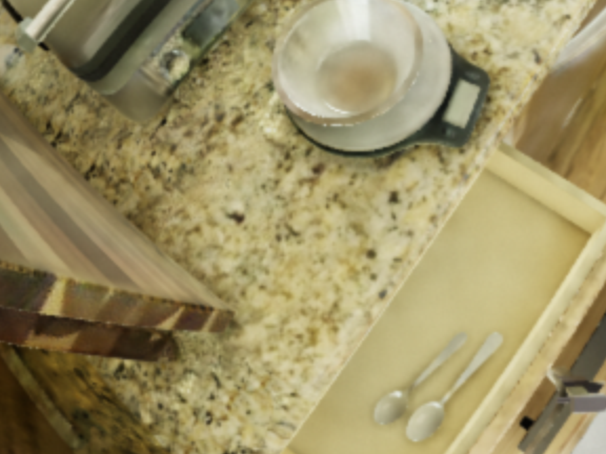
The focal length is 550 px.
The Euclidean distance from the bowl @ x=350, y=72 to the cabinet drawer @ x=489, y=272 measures 28.0 cm.
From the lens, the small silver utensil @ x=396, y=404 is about 60.2 cm away.
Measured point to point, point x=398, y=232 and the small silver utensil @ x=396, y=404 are 23.1 cm apart.
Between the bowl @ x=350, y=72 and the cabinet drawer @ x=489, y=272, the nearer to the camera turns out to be the bowl.
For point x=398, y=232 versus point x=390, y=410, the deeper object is point x=390, y=410.
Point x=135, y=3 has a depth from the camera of 49.5 cm.
